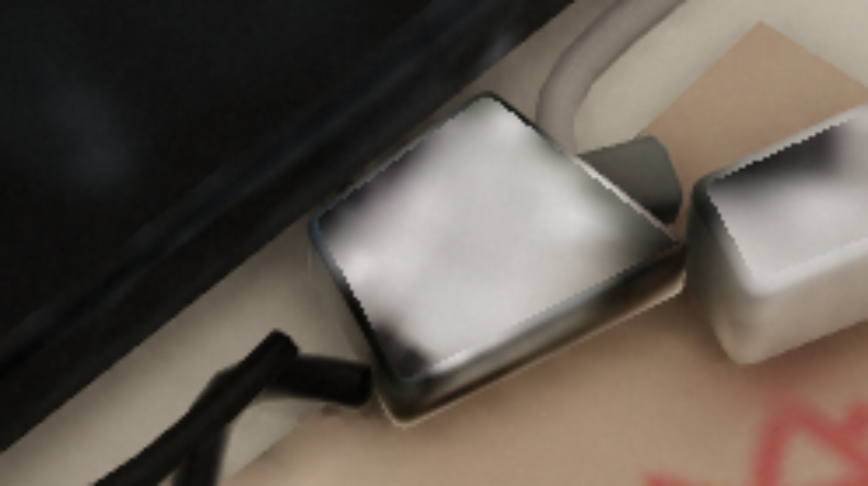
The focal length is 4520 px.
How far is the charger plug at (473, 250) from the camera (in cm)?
87.4
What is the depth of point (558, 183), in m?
0.868
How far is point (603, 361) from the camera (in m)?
0.876
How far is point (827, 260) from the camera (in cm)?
84.6
